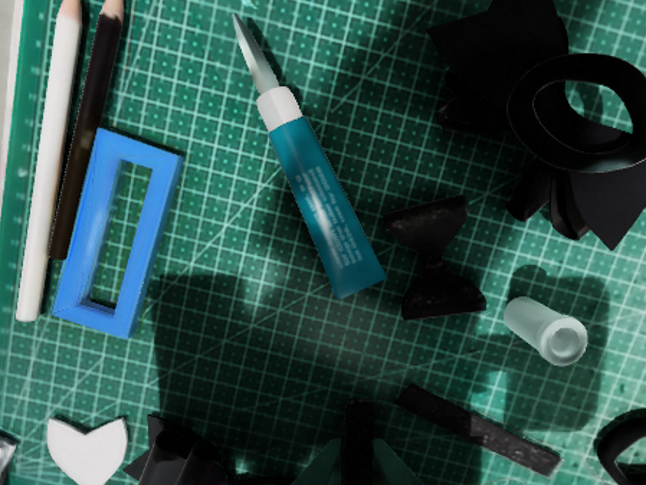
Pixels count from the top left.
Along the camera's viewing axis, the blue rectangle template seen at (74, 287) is 14.1 centimeters out.
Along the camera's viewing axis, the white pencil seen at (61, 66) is 12.7 centimeters out.
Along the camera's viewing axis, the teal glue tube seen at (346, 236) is 12.4 centimeters out.
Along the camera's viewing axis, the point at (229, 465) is 14.9 centimeters out.
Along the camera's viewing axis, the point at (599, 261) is 11.8 centimeters out.
